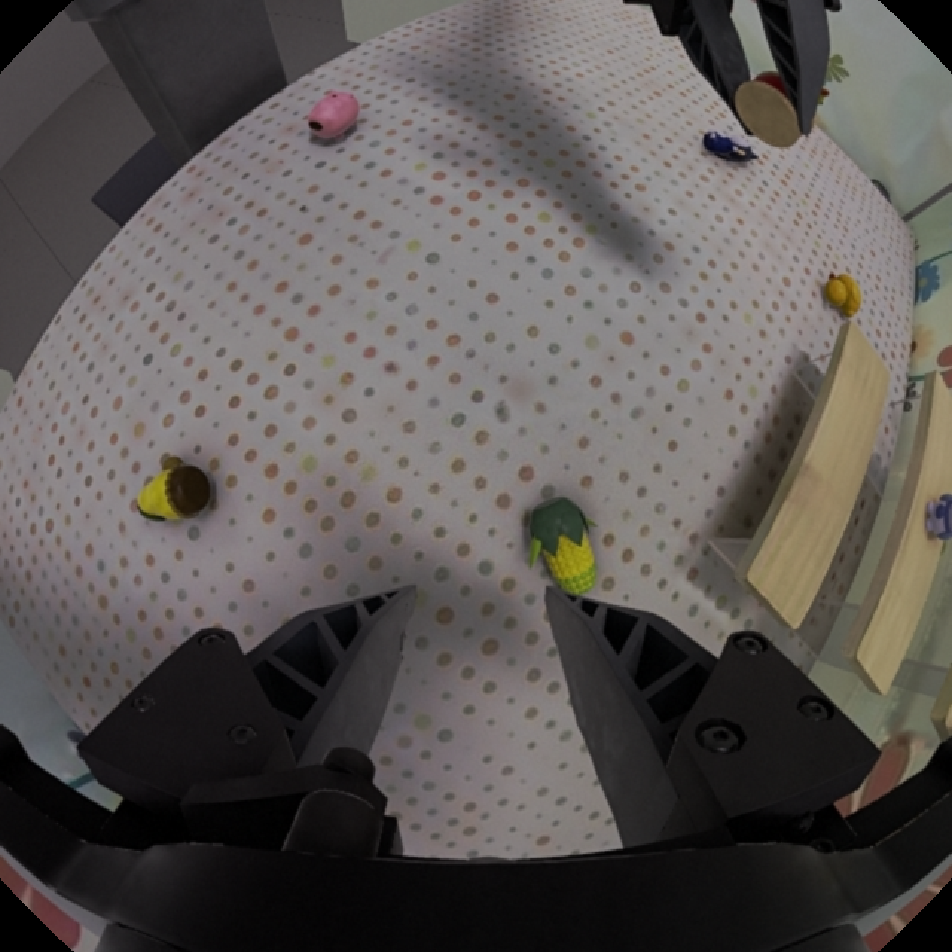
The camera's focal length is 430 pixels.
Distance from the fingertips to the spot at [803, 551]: 0.177 metres.
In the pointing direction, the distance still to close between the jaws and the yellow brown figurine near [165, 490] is 0.060 metres.
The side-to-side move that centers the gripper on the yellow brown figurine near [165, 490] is 0.157 metres left.
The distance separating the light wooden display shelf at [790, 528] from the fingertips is 0.167 metres.
